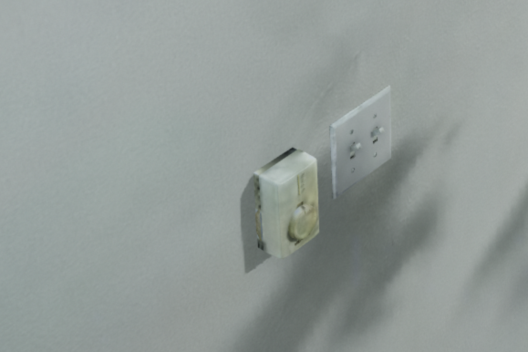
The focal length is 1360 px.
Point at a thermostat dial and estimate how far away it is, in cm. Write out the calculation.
Position in the image: (298, 219)
Endpoints: (294, 238), (310, 205)
Span in pixels = √((310 - 294)² + (238 - 205)²) = 37 px
Physical span ≈ 4.4 cm
Distance from the camera = focal length × physical span / span in pixels = 1360 × 4.4 / 37 = 161.7 cm
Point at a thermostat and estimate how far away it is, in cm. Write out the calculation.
Position in the image: (290, 172)
Endpoints: (284, 152), (288, 255)
Span in pixels = √((288 - 284)² + (255 - 152)²) = 103 px
Physical span ≈ 12.5 cm
Distance from the camera = focal length × physical span / span in pixels = 1360 × 12.5 / 103 = 165.0 cm
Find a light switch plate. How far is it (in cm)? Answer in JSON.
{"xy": [362, 161], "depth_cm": 176.4}
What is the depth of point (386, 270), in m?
1.922
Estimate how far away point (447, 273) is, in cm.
206.7
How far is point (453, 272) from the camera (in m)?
2.082
